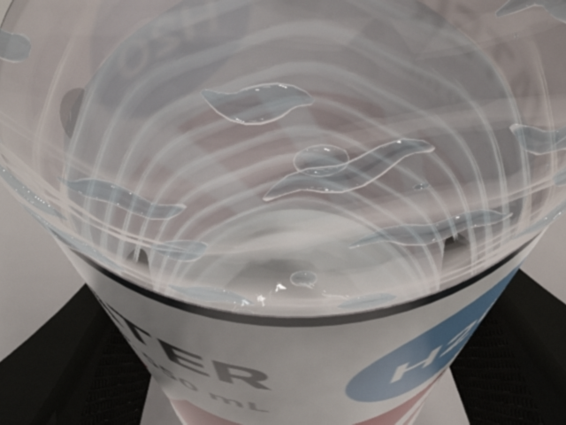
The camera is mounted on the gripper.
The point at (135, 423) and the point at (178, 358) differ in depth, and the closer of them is the point at (178, 358).
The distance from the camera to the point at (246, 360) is 6.1 cm.
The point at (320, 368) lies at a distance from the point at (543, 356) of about 3.5 cm.
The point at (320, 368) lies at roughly 6.3 cm from the camera.
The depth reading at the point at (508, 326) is 9.1 cm.
